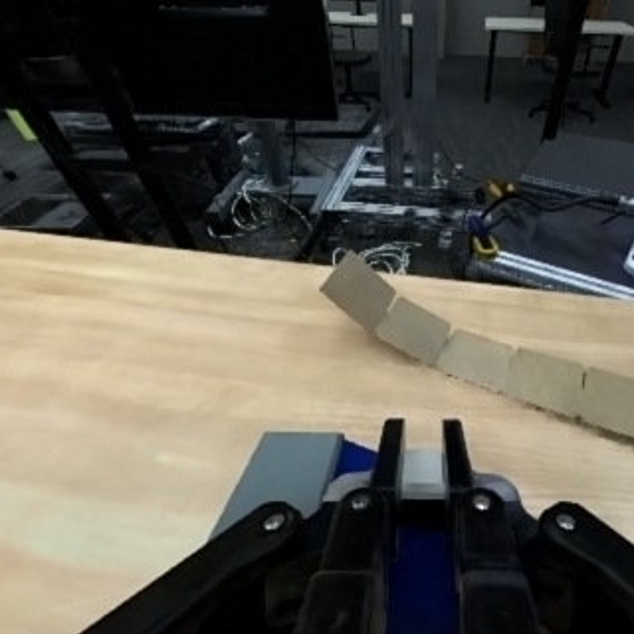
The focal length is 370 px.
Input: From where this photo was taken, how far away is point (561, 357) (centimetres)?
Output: 23.8 centimetres or so.
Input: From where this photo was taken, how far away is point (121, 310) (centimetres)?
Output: 37.2 centimetres or so.
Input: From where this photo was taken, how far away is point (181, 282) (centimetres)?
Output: 38.4 centimetres or so.
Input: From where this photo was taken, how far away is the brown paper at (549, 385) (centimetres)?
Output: 22.3 centimetres or so.
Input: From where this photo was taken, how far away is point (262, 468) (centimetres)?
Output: 15.3 centimetres or so.
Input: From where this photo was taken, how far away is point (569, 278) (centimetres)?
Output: 38.9 centimetres or so.
